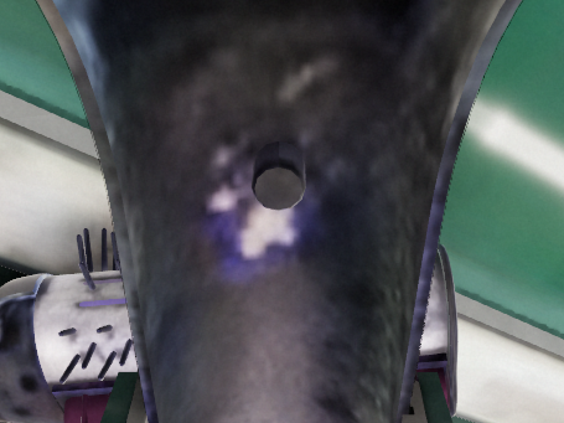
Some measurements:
Operator: farther from camera: the point at 445,180 or the point at 79,145?
Robot: the point at 79,145
Operator: I'm checking: the point at 475,299 further than 700 millimetres from the camera? True or false?
Robot: false
Operator: how far away is the grey handle cover shell seen at 269,182 from the camera in this shot
Measure in mm.
Robot: 111 millimetres
Operator: The point at 454,5 is how far from the camera (mm)?
Robot: 97 millimetres
